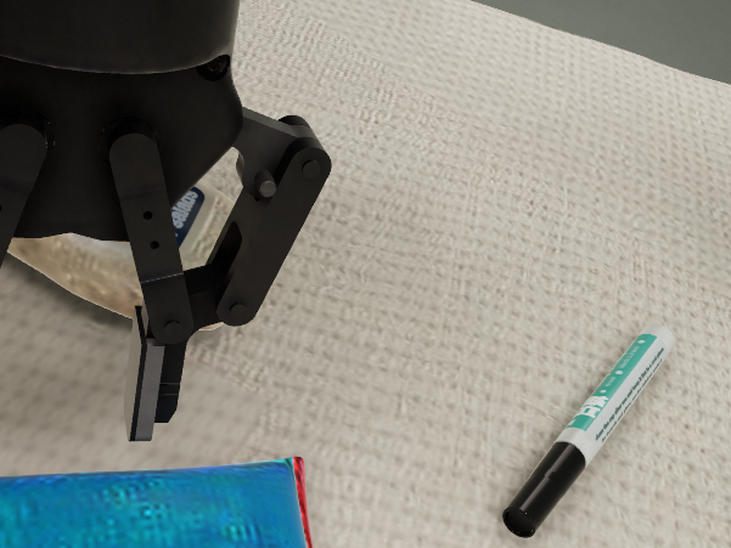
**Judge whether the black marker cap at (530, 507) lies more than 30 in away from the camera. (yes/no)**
no

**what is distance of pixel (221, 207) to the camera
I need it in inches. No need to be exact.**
15

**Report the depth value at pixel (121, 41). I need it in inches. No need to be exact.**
8

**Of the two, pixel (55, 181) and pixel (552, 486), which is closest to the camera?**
pixel (55, 181)

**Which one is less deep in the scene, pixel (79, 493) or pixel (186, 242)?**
pixel (79, 493)

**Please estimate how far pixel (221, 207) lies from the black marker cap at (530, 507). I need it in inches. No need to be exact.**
7

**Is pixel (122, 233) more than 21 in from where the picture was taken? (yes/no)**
no

